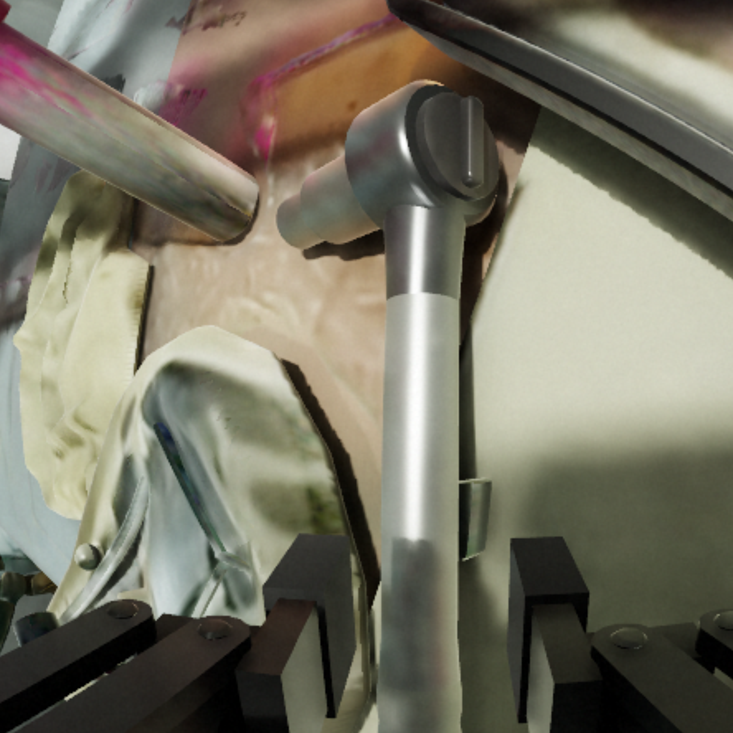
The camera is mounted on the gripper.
Between the point at column 288, row 555 and the point at column 570, row 137, the object deeper in the scene is the point at column 570, row 137.
The range from the camera to the silver socket wrench @ column 397, row 154 is 11 centimeters.
The range from the camera to the point at column 634, row 327 is 11 centimeters.
Relative to the camera, the point at column 685, row 106 sits at a depth of 9 centimeters.
The point at column 501, row 238 has a depth from the camera of 13 centimeters.
The estimated distance from the point at column 570, row 137 to the silver socket wrench @ column 397, row 154 is 4 centimeters.
The z-distance from the camera to the point at column 583, row 268 is 12 centimeters.
